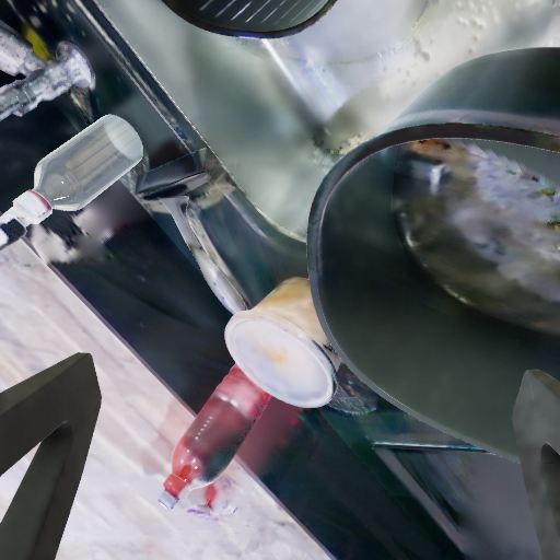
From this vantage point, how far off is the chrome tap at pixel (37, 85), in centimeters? Depth: 47.1 cm.
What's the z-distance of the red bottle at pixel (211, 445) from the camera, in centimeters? 54.1 cm.
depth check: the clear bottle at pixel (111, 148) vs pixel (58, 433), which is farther The clear bottle at pixel (111, 148) is more distant.
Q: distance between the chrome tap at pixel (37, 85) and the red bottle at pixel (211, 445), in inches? 14.2 in or so.
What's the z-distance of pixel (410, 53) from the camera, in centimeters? Pixel (410, 53) sits about 50.0 cm away.
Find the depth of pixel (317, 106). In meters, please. Looks like 0.584 m.
